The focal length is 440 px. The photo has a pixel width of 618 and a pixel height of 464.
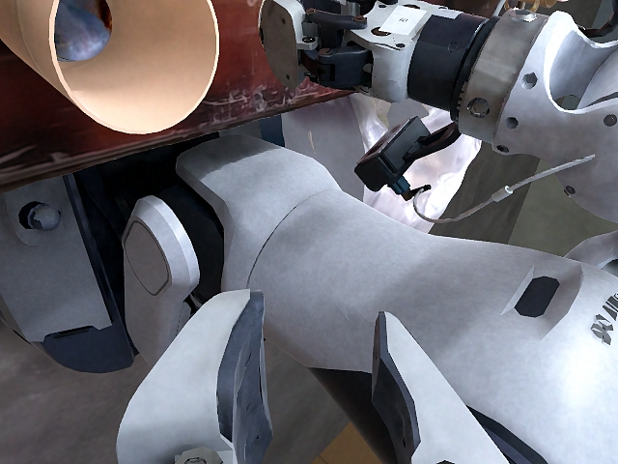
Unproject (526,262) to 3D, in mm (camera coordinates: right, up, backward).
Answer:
(219, -31, -439)

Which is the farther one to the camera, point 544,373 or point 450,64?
point 544,373

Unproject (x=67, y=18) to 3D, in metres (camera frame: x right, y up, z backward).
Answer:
(-0.160, 0.141, -0.290)

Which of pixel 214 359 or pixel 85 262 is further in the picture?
pixel 85 262

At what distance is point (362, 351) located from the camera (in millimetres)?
416

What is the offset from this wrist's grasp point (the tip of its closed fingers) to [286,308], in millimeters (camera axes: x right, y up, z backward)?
(-29, -62, -359)

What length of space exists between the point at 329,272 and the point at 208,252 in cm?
19.2

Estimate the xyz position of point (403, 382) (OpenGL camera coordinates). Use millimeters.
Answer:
(21, -33, -96)

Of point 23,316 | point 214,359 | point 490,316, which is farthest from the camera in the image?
point 23,316

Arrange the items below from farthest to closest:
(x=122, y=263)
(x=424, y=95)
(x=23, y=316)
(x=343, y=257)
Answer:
1. (x=122, y=263)
2. (x=23, y=316)
3. (x=343, y=257)
4. (x=424, y=95)

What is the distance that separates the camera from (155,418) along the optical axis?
0.07m

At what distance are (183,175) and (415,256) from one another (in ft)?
1.02

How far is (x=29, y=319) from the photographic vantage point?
2.588 ft

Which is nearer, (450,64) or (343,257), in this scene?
(450,64)

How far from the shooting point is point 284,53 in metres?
0.31

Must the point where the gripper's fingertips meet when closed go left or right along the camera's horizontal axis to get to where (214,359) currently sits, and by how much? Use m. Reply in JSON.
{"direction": "left", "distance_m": 0.020}

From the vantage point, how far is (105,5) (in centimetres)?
30.2

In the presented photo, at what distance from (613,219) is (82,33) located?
34.9cm

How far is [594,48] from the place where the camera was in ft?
0.85

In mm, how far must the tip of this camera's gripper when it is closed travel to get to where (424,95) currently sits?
201

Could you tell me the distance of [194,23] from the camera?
26.0 cm

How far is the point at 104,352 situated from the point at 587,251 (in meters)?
0.91

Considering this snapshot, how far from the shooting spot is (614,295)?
37.9cm

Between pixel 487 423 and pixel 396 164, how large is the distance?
0.21 metres

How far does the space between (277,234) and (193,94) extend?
249 mm

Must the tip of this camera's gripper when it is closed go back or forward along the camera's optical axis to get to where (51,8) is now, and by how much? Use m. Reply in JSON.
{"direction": "forward", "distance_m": 0.067}

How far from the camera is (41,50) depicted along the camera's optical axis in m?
0.21
